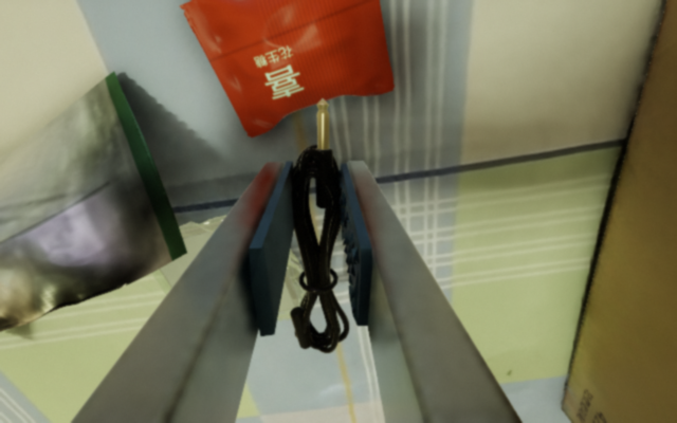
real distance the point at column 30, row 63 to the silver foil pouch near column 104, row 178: 63 millimetres
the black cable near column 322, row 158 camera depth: 79 millimetres
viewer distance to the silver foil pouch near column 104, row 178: 92 millimetres
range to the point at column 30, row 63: 105 millimetres
